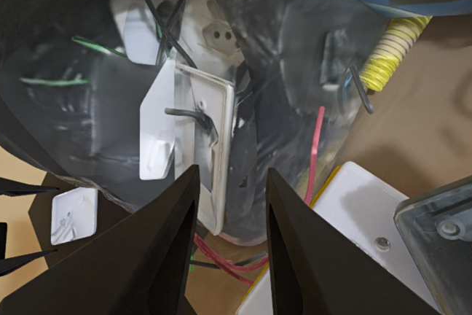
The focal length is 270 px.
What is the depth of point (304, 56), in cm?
16.0
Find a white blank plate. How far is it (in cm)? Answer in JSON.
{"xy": [84, 204], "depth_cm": 37.0}
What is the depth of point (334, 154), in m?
0.18
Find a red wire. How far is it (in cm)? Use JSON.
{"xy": [312, 172], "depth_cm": 14.0}
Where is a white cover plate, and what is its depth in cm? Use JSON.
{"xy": [188, 80], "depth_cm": 19.4}
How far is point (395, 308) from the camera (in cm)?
4.5
